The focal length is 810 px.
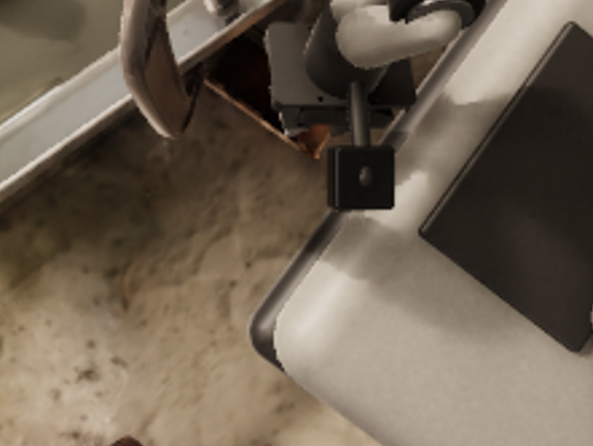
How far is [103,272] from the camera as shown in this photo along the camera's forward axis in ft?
2.503

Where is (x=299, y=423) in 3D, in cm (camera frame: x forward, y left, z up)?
(78.6, -0.4, -18.6)

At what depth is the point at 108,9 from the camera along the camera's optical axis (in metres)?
0.645

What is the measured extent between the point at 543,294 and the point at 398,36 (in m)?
0.231

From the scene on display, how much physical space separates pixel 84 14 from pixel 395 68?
0.256m

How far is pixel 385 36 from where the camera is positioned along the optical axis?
18.92 inches

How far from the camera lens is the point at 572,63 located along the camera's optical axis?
590mm

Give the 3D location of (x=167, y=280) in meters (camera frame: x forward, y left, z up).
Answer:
(0.769, 0.119, -0.052)

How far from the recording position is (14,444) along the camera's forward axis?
0.758 m

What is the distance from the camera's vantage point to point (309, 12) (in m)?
0.779

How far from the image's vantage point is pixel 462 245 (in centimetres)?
58.2

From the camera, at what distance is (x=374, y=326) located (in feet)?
1.914

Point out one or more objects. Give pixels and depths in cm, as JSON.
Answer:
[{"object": "grey clamp", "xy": [165, 81], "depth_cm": 53.4}]
